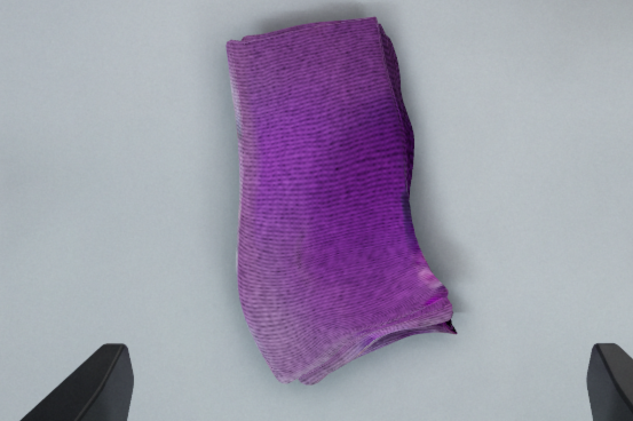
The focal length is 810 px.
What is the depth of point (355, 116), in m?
0.34
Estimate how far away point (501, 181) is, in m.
0.37
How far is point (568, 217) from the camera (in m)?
0.37
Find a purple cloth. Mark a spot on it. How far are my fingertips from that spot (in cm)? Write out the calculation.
Where the fingertips would meet: at (360, 363), depth: about 15.2 cm
Purple cloth: at (345, 280), depth: about 33.7 cm
Forward = object depth - fingertip depth = 33.7 - 15.2 = 18.5 cm
Right of the fingertips: about -0.8 cm
Down from the fingertips: about 0.6 cm
Straight-line distance = sqrt(forward^2 + right^2 + down^2) = sqrt(18.5^2 + (-0.8)^2 + 0.6^2) = 18.5 cm
